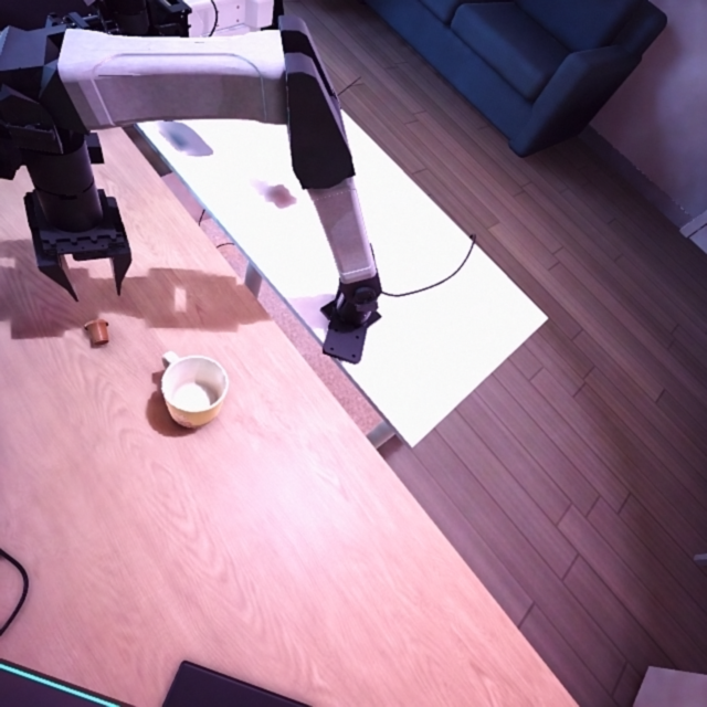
distance camera the point at 303,333
(in meters) Just the number. -> 1.614
The point at 488,396 is how far from the point at 303,333? (in meters) Just the number. -> 0.810
What is the direct line distance between the point at 470,587 and the point at 495,307? (in meters) Just the number. -> 0.559
